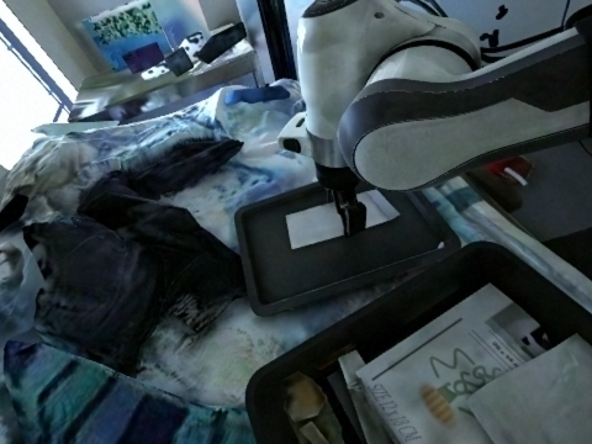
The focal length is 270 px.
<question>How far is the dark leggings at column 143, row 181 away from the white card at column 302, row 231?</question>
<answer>About 43 cm.</answer>
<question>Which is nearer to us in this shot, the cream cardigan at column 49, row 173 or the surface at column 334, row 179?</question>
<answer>The surface at column 334, row 179.</answer>
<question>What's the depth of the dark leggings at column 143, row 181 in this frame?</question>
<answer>About 65 cm.</answer>
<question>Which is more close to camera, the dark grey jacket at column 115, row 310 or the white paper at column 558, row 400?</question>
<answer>The white paper.</answer>
